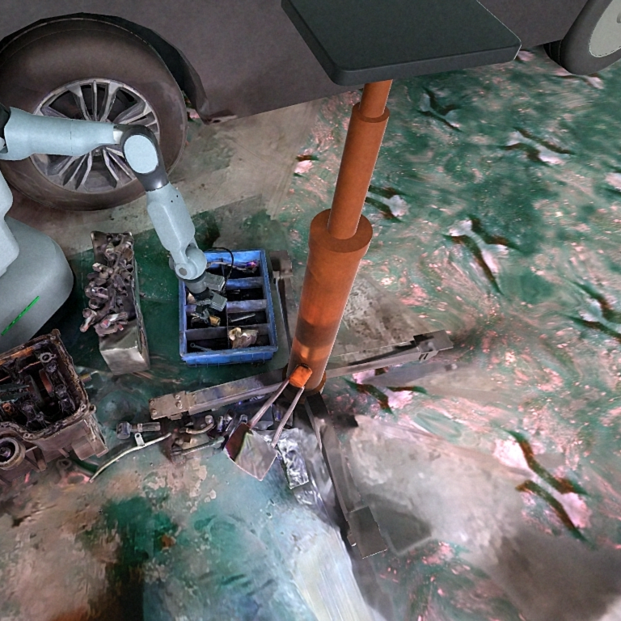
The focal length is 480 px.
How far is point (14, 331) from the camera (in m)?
1.482
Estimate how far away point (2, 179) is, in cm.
115.4
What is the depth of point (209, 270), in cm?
185.8
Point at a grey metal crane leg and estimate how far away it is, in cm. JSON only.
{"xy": [158, 408], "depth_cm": 143.9}
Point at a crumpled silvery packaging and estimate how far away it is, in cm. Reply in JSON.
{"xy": [293, 449], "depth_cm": 147.7}
